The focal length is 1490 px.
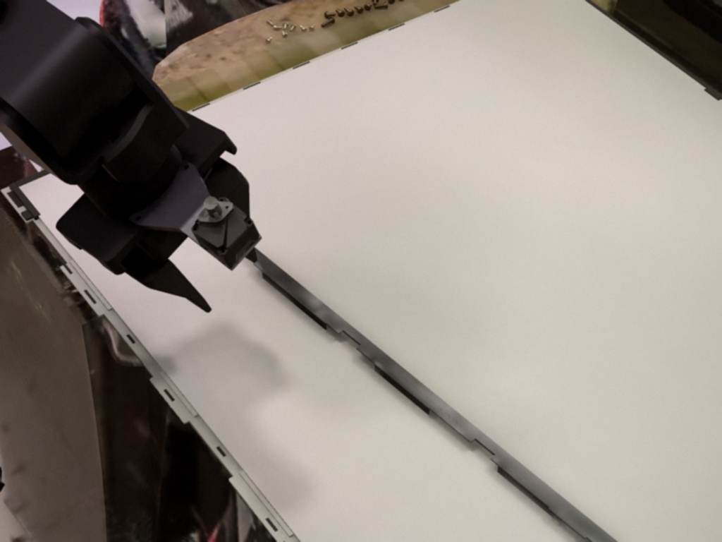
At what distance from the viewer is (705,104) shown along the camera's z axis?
118.6 centimetres

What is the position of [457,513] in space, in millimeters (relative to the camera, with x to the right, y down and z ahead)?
(59, 146, 902)

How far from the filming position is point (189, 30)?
1754mm

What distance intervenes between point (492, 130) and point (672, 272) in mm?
191

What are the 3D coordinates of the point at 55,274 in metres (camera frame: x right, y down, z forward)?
(-0.307, 0.003, 1.500)

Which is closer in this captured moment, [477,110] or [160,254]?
[160,254]

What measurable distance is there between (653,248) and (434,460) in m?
0.254

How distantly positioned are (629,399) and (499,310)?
110 millimetres

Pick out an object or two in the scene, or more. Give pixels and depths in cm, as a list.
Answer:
- long grey edge strip [553, 507]: 89.8 cm

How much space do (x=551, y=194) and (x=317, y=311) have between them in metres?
0.216

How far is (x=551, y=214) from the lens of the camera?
1.091m

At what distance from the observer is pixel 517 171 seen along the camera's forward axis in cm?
112.3

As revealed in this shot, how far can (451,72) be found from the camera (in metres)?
1.205

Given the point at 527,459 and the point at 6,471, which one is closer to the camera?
the point at 527,459

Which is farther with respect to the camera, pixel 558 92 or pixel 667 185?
pixel 558 92

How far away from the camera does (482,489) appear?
91.6 cm

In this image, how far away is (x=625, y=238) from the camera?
42.37 inches

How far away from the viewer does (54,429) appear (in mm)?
1685
